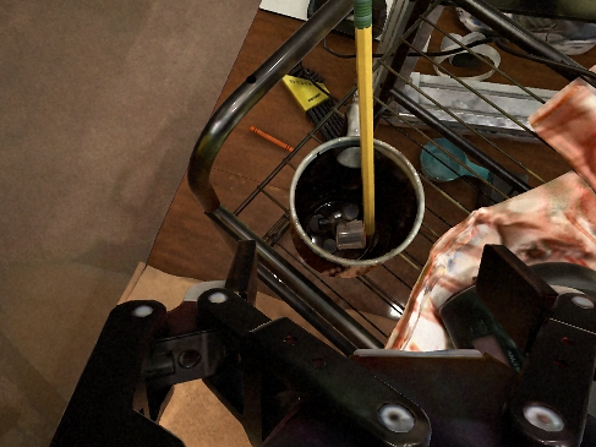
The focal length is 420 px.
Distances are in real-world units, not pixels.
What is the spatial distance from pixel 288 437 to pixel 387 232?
0.718 ft

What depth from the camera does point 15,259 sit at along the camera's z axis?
54.13 inches

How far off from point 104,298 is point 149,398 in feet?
4.56

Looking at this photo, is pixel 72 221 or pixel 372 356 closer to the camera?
pixel 372 356

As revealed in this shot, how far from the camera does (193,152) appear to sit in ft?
0.79

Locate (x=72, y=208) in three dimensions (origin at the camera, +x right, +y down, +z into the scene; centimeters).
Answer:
(-77.3, -5.0, 142.3)

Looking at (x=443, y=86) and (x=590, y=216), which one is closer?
(x=590, y=216)

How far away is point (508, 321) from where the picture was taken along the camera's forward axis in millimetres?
140

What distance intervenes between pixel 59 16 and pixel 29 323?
45.92 inches

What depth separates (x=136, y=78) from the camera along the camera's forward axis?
61.24 inches

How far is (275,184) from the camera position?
0.65m

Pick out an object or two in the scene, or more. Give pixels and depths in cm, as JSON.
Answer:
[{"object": "yellow pencil", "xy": [362, 85], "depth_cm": 20.0}, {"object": "dark wire rack", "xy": [283, 58], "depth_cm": 23.9}]

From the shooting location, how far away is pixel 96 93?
1.53 m

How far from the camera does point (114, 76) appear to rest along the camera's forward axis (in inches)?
61.23

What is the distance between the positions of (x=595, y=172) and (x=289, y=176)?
420 millimetres

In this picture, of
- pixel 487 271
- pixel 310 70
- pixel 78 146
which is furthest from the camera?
pixel 78 146

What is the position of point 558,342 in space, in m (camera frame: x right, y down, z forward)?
(0.057, 0.026, 0.092)

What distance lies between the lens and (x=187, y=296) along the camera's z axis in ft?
0.40
